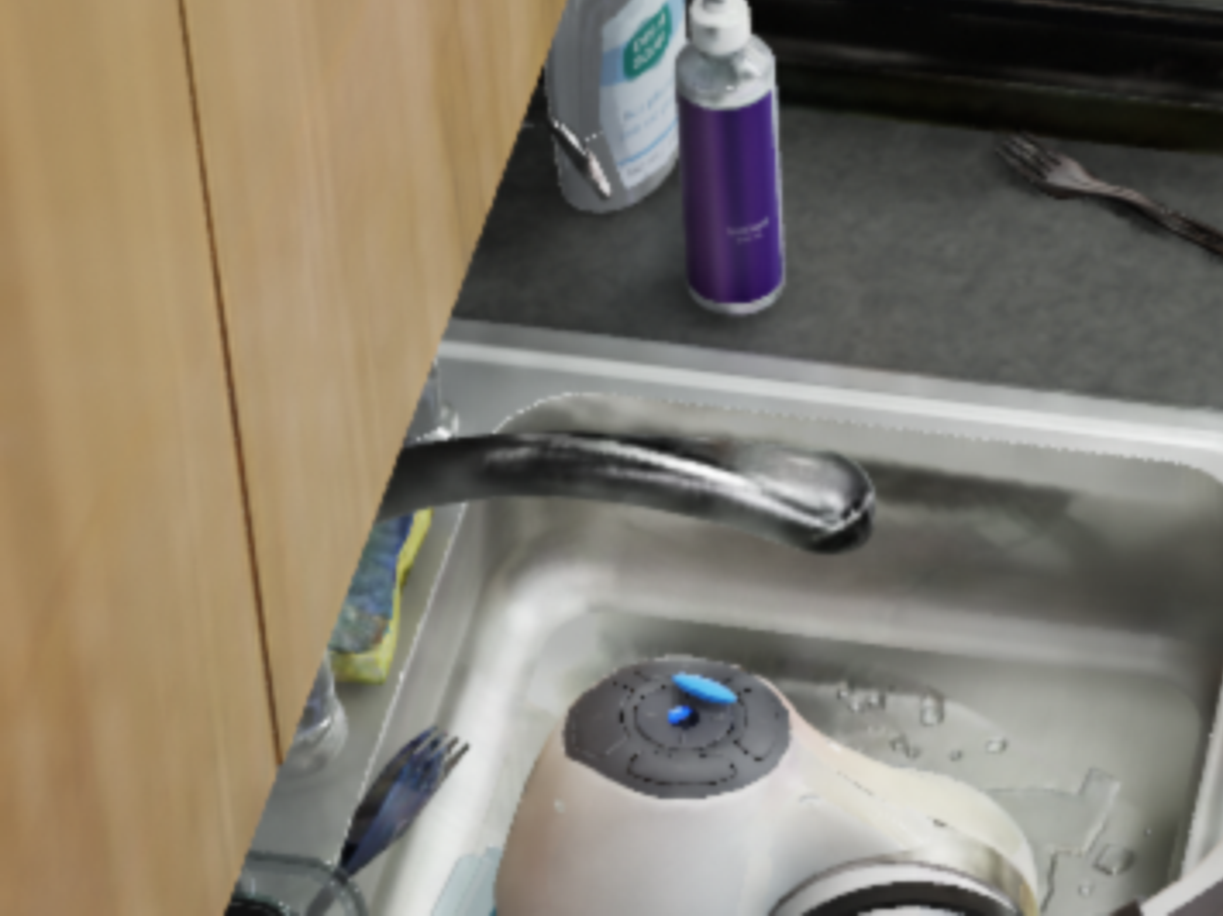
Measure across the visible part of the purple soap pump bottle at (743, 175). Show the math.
Actual size ~ 4.6 cm
Opposite edges: (682, 179), (781, 173)
Apparent size = sqrt((781 - 682)**2 + (179 - 173)**2) = 99 px
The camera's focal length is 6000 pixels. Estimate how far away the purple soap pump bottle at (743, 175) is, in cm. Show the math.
Depth = focal length * actual size / apparent size = 6000 * 4.6 / 99 = 278.8 cm
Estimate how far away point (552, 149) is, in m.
2.952
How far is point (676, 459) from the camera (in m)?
2.504
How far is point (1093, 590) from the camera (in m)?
2.852
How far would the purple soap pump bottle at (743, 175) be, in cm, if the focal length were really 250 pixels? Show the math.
Depth = focal length * actual size / apparent size = 250 * 4.6 / 99 = 11.6 cm
